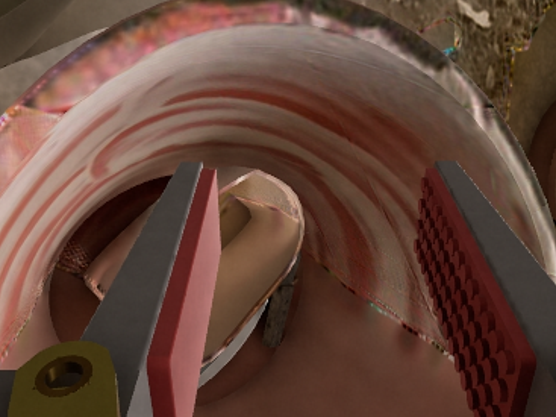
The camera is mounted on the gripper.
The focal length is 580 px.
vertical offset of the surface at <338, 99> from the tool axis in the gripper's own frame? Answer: Down: 2.5 centimetres.
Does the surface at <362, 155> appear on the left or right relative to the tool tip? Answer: Right.
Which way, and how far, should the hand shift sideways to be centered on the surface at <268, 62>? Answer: Left: 1.4 centimetres.
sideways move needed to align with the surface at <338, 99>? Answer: Right: 1.8 centimetres.
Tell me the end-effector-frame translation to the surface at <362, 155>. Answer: Right: 3.3 centimetres; down: 6.0 centimetres; forward: 16.0 centimetres.
